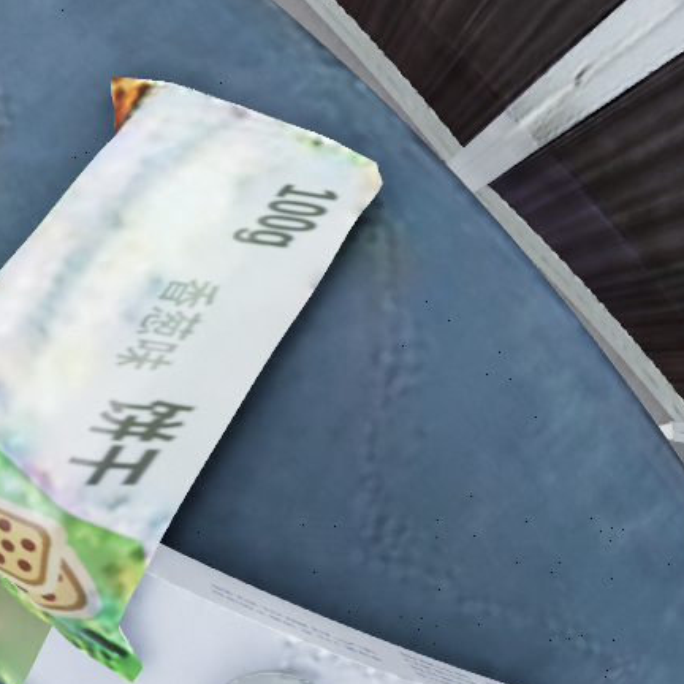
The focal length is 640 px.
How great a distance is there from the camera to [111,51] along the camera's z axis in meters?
0.210

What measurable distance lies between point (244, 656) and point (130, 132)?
16.6 cm

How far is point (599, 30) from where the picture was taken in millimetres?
535

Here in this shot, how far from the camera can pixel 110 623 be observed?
0.156 meters

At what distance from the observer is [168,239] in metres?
0.176

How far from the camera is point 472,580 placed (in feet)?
0.750

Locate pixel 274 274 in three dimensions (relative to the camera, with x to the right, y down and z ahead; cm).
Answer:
(-1.9, -2.0, 18.4)

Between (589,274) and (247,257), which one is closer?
(247,257)

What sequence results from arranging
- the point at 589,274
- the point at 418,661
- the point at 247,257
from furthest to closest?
the point at 589,274
the point at 418,661
the point at 247,257

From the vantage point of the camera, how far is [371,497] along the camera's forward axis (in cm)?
22.2

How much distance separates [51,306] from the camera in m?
0.164

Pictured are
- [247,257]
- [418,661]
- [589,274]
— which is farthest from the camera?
[589,274]

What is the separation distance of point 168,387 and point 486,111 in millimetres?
755

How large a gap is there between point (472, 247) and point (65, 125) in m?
0.155

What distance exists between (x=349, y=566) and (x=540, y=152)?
2.223 ft

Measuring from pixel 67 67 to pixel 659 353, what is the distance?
952 mm

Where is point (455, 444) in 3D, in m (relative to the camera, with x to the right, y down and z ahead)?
(0.041, 0.037, 0.229)

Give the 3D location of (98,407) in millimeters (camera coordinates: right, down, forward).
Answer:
(-64, 17, 159)

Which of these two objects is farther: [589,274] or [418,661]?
[589,274]

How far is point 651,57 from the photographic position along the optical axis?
1.637 feet

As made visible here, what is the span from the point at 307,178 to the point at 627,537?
0.191 metres

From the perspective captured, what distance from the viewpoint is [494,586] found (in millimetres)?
230
